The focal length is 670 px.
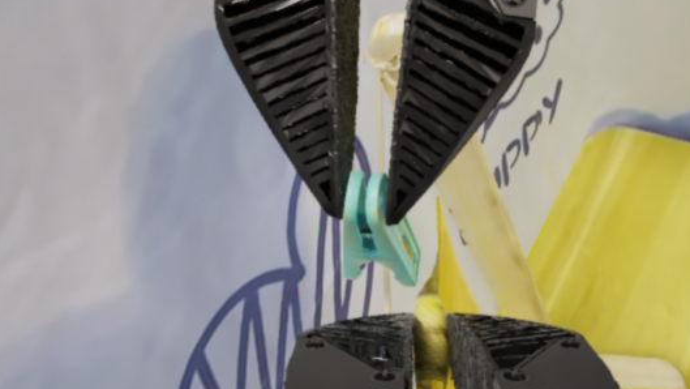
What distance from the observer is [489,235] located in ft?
1.271

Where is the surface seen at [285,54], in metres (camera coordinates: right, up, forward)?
(-0.013, 0.030, 0.143)

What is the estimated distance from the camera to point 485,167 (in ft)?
1.087

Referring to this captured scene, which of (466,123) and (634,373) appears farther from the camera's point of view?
(634,373)

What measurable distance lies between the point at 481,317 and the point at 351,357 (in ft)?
0.174

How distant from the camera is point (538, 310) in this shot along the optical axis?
47.6 cm

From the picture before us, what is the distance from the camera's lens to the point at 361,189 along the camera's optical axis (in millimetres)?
165

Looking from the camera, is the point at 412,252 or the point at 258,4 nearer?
the point at 258,4

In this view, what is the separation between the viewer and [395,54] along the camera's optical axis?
0.263 metres

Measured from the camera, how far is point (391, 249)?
0.554 feet

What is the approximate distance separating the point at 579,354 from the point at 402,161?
0.057m

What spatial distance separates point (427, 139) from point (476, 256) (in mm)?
286

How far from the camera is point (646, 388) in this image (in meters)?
0.566

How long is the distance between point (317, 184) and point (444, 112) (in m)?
0.033

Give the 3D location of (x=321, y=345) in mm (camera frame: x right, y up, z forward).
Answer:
(-5, -34, 151)

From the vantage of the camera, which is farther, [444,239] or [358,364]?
[444,239]

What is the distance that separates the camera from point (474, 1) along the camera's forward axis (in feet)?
0.431
